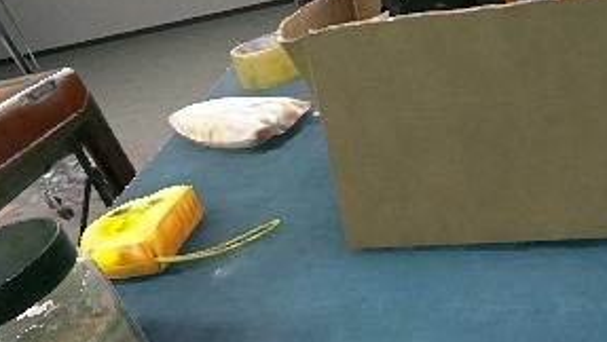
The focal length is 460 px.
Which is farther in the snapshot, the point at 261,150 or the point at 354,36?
the point at 261,150

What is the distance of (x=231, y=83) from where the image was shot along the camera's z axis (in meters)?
0.759

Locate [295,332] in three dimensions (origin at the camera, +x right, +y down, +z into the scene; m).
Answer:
(0.000, 0.092, 0.280)

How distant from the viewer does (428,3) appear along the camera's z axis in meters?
0.250

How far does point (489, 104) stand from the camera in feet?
0.734

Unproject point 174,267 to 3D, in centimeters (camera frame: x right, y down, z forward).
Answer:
(-8.7, 6.9, 37.6)

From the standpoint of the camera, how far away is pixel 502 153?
238 mm

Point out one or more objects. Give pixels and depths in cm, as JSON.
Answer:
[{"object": "cream patterned packet", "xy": [216, 121], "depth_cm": 53.2}, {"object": "yellow tape measure", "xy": [138, 222], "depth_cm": 38.0}, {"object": "cardboard box", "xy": [555, 136], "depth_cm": 22.1}]

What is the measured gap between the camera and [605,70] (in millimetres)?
192

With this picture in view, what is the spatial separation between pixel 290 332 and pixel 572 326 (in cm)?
15.5

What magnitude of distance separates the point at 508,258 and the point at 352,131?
4.89 inches

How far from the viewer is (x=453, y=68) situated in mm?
219

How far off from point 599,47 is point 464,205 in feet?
0.387

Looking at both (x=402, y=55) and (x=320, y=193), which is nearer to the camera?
(x=402, y=55)

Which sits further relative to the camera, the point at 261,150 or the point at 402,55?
the point at 261,150

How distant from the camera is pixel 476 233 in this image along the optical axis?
0.277 metres

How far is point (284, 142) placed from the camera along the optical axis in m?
0.511
